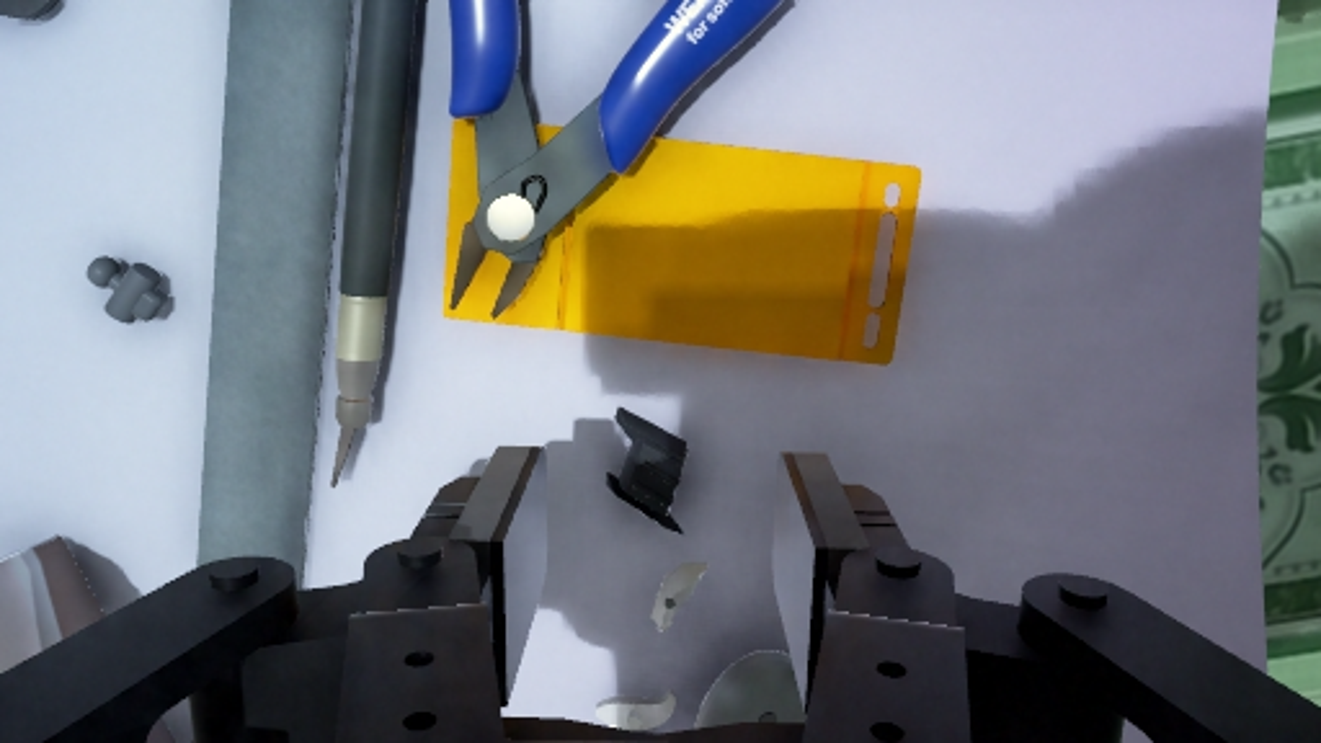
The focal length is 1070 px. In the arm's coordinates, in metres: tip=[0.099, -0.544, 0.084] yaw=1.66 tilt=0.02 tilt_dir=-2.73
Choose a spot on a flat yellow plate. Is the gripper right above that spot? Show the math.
Flat yellow plate: at (635, 241)
Spot straight below the gripper: (664, 428)
Error right in the image ≈ -0.006 m
Error up in the image ≈ 0.037 m
Image right, in the arm's axes = (cos(yaw), sin(yaw)) = (cos(1.66), sin(1.66)) = (-0.089, 0.996)
Image up, in the arm's axes = (-sin(yaw), cos(yaw)) = (-0.996, -0.089)
Move = error right · image right + error up · image up = -0.006 · (-0.089, 0.996) + 0.037 · (-0.996, -0.089) = (-0.036, -0.009) m
New position = tip + move = (0.099, -0.544) + (-0.036, -0.009) = (0.063, -0.553) m
Length of the move = √((-0.036)² + (-0.009)²) = 0.037 m
Lined up (within 0.02 m)? 0.037 ≥ 0.02, so no
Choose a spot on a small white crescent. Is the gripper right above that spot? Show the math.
Small white crescent: at (630, 713)
Spot straight below the gripper: (664, 428)
Error right in the image ≈ -0.006 m
Error up in the image ≈ -0.058 m
Image right, in the arm's axes = (cos(yaw), sin(yaw)) = (cos(1.66), sin(1.66)) = (-0.089, 0.996)
Image up, in the arm's axes = (-sin(yaw), cos(yaw)) = (-0.996, -0.089)
Move = error right · image right + error up · image up = -0.006 · (-0.089, 0.996) + (-0.058) · (-0.996, -0.089) = (0.058, -0.001) m
New position = tip + move = (0.099, -0.544) + (0.058, -0.001) = (0.157, -0.545) m
Length of the move = √(0.058² + (-0.001)²) = 0.058 m
Lined up (within 0.02 m)? 0.058 ≥ 0.02, so no
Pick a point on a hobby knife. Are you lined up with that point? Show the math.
Hobby knife: at (390, 42)
Spot straight below the gripper: (664, 428)
Error right in the image ≈ -0.047 m
Error up in the image ≈ 0.070 m
Image right, in the arm's axes = (cos(yaw), sin(yaw)) = (cos(1.66), sin(1.66)) = (-0.089, 0.996)
Image up, in the arm's axes = (-sin(yaw), cos(yaw)) = (-0.996, -0.089)
Move = error right · image right + error up · image up = -0.047 · (-0.089, 0.996) + 0.070 · (-0.996, -0.089) = (-0.066, -0.053) m
New position = tip + move = (0.099, -0.544) + (-0.066, -0.053) = (0.033, -0.597) m
Length of the move = √((-0.066)² + (-0.053)²) = 0.085 m
Lined up (within 0.02 m)? 0.085 ≥ 0.02, so no
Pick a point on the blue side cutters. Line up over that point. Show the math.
Blue side cutters: at (512, 171)
Spot straight below the gripper: (664, 428)
Error right in the image ≈ -0.027 m
Error up in the image ≈ 0.049 m
Image right, in the arm's axes = (cos(yaw), sin(yaw)) = (cos(1.66), sin(1.66)) = (-0.089, 0.996)
Image up, in the arm's axes = (-sin(yaw), cos(yaw)) = (-0.996, -0.089)
Move = error right · image right + error up · image up = -0.027 · (-0.089, 0.996) + 0.049 · (-0.996, -0.089) = (-0.046, -0.031) m
New position = tip + move = (0.099, -0.544) + (-0.046, -0.031) = (0.053, -0.575) m
Length of the move = √((-0.046)² + (-0.031)²) = 0.055 m
Lined up before the move (within 0.02 m)? 0.055 ≥ 0.02, so no
